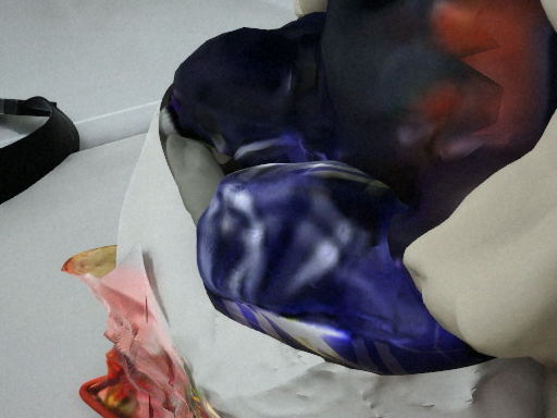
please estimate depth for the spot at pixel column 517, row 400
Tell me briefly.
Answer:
Estimated at 0.699 m.
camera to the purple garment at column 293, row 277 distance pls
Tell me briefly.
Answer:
Depth: 0.752 m.
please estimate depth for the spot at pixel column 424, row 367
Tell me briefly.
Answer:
Its depth is about 0.744 m.
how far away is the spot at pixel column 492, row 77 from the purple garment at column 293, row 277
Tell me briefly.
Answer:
roughly 0.112 m
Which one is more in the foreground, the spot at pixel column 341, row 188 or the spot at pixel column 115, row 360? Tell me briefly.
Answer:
The spot at pixel column 341, row 188 is closer.
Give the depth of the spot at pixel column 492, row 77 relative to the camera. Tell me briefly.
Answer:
It's about 0.729 m away.
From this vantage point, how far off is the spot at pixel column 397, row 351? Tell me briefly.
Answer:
The depth is 0.729 m.
